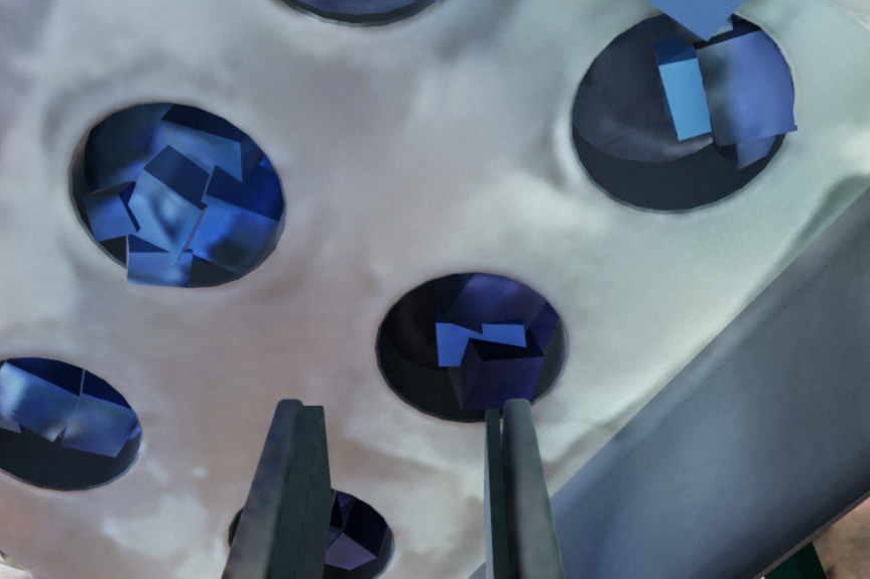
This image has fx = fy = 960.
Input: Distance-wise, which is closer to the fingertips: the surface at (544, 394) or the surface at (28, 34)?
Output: the surface at (544, 394)
